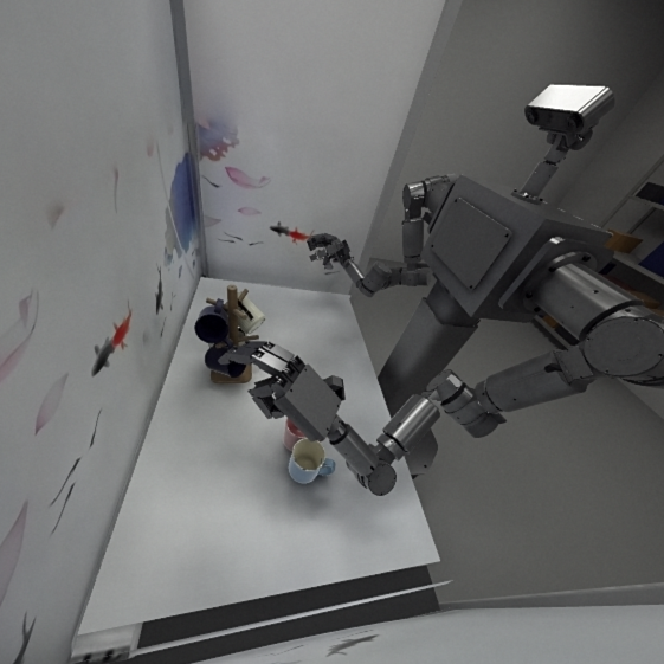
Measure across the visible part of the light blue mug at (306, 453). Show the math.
Real size: about 9.6 cm
Endpoints: (301, 439), (315, 476)
Apparent size = sqrt((315 - 301)^2 + (476 - 439)^2) = 40 px
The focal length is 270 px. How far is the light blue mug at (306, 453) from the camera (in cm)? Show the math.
Distance from the camera = focal length * real size / apparent size = 270 * 9.6 / 40 = 64.8 cm
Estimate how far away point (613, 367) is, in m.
0.366
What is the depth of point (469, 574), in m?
1.254
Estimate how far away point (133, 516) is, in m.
0.553
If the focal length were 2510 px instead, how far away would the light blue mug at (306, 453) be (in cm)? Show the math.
Distance from the camera = focal length * real size / apparent size = 2510 * 9.6 / 40 = 602.4 cm
